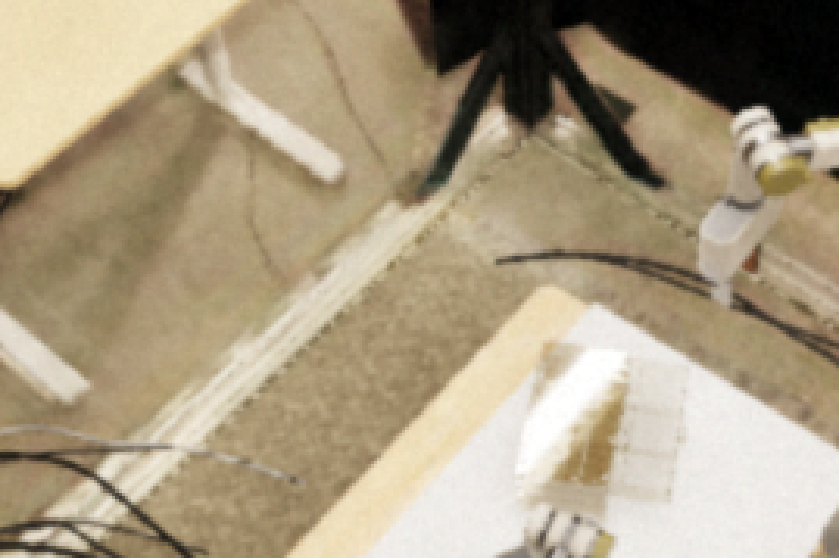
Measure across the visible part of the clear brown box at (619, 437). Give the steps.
Actual size ≈ 22.1 cm
Opposite edges: (524, 423), (676, 446)
Apparent size = sqrt((676 - 524)^2 + (446 - 423)^2) = 154 px
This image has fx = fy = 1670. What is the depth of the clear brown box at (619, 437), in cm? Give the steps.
Distance from the camera = focal length * actual size / apparent size = 1670 * 22.1 / 154 = 239.7 cm
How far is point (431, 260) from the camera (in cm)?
342.6
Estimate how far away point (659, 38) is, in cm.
368.8
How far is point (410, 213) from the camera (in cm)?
345.5
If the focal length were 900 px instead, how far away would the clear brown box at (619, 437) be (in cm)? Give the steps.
Distance from the camera = focal length * actual size / apparent size = 900 * 22.1 / 154 = 129.2 cm
